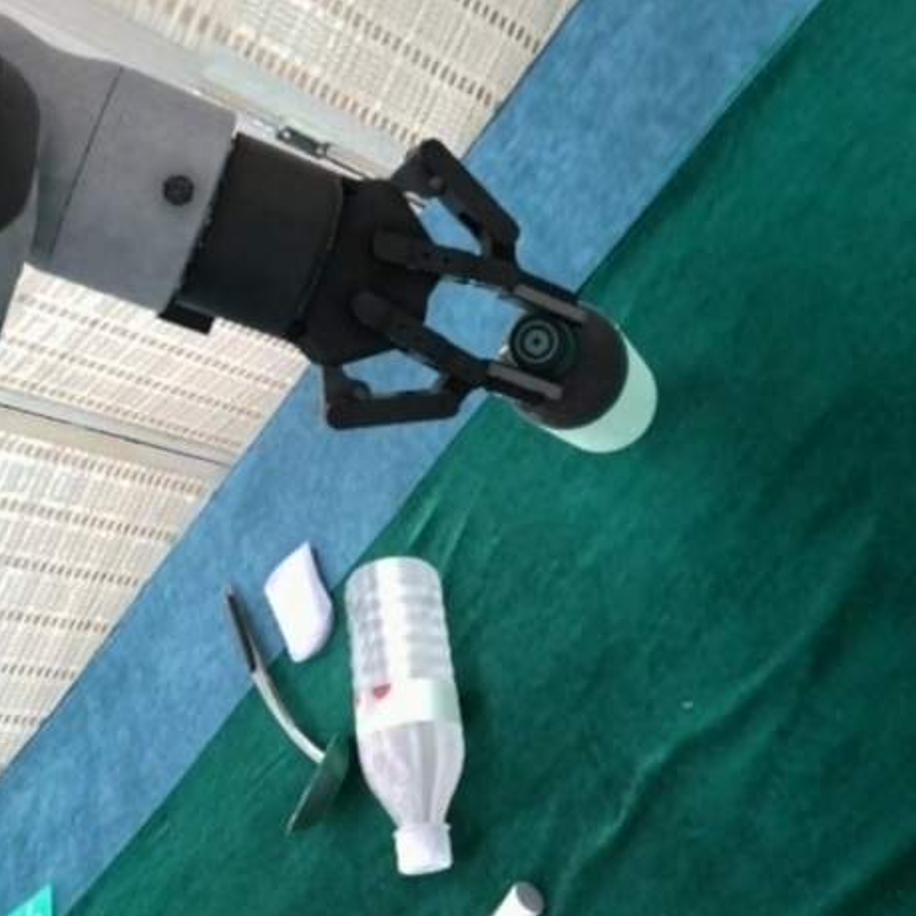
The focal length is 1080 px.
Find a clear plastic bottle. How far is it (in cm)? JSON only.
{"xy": [403, 594], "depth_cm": 72.9}
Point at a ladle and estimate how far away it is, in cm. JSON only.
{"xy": [323, 789], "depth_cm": 74.3}
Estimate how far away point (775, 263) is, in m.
0.649
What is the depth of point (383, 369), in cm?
91.6
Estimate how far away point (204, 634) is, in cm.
99.8
